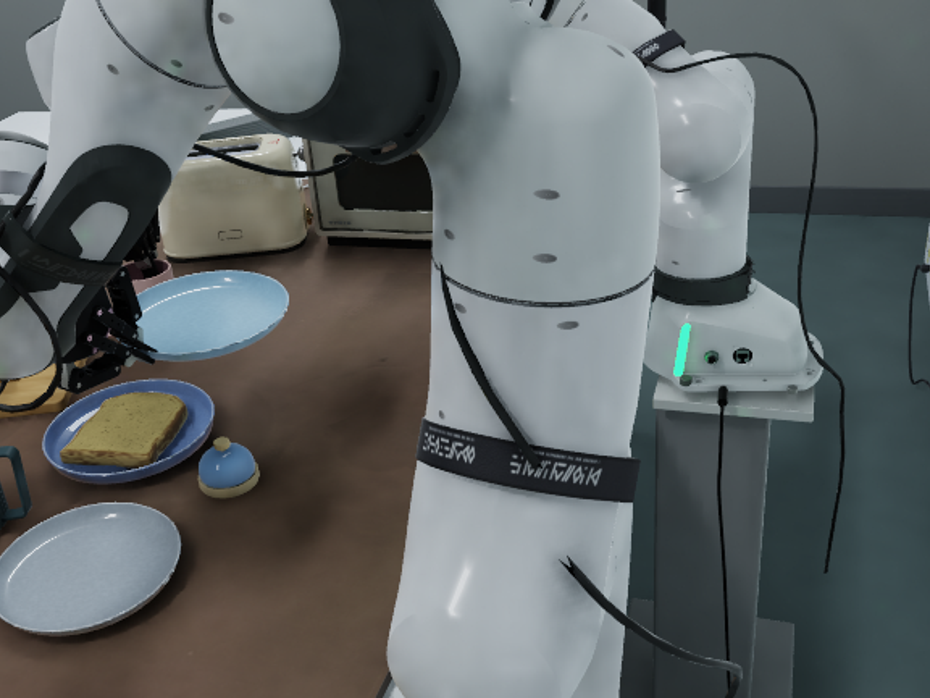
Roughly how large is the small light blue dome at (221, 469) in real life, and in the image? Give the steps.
Physical size: about 6.3 cm
Edge pixels: (201, 459), (254, 485)
Size in pixels = sqrt((254 - 201)^2 + (485 - 459)^2) = 59 px
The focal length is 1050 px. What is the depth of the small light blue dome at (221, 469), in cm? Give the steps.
Distance from the camera = focal length * physical size / size in pixels = 1050 * 6.3 / 59 = 112.1 cm
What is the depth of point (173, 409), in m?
1.225
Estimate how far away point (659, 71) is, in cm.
118.8
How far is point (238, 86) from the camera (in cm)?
46.7
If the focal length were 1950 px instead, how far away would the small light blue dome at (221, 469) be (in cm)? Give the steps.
Distance from the camera = focal length * physical size / size in pixels = 1950 * 6.3 / 59 = 208.2 cm
